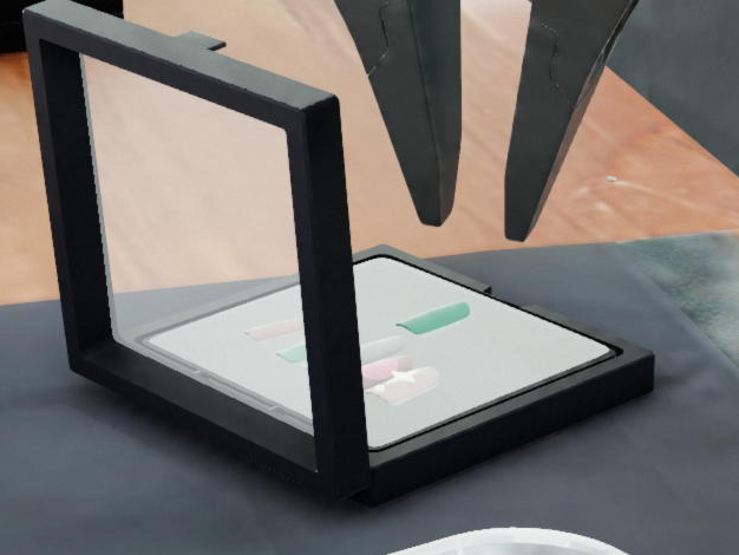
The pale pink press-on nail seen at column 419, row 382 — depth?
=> Approx. 64.5 cm.
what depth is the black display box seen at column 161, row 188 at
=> Approx. 62.8 cm.
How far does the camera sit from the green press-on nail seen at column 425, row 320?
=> Approx. 67.6 cm.
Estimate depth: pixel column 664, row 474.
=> Approx. 62.9 cm.
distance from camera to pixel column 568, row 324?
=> Approx. 67.9 cm.
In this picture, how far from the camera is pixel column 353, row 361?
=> Approx. 59.5 cm.
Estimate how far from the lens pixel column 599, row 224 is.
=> Approx. 76.8 cm.
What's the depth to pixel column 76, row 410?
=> Approx. 66.0 cm.
